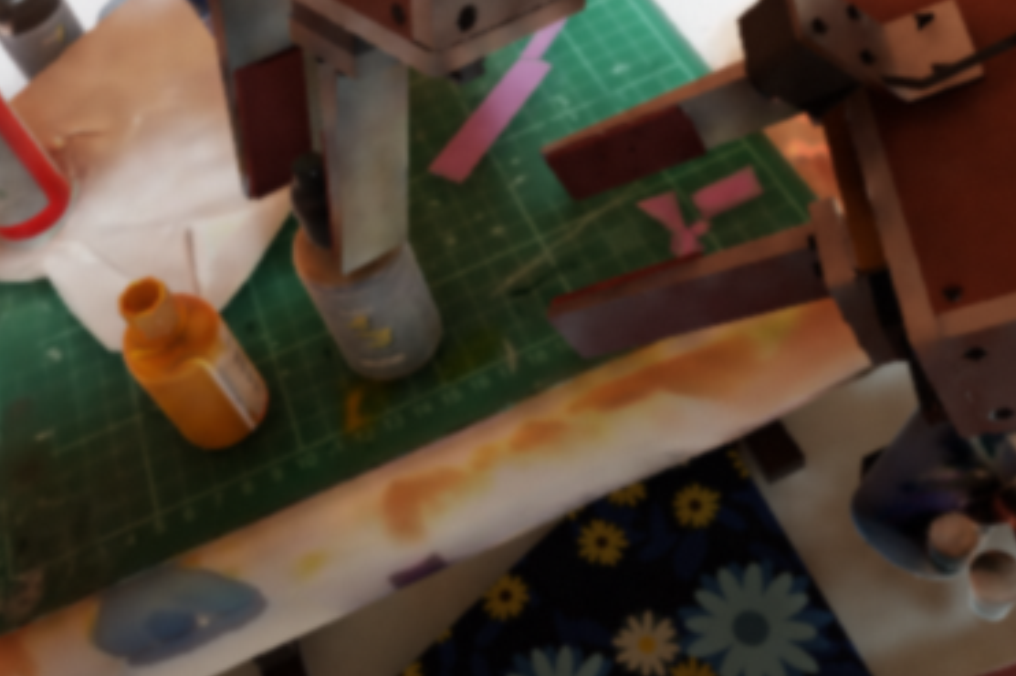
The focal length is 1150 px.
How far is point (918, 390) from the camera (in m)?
0.257
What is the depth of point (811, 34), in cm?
25.5
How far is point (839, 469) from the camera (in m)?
1.053
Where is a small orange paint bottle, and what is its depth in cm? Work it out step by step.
Position in the image: (217, 384)
Edge pixels: (148, 392), (228, 328)
Span in pixels = sqrt((228 - 148)**2 + (392 - 328)**2) = 102 px
Actual span ~ 3.0 cm
Depth = focal length * actual span / span in pixels = 1150 * 3.0 / 102 = 33.8 cm
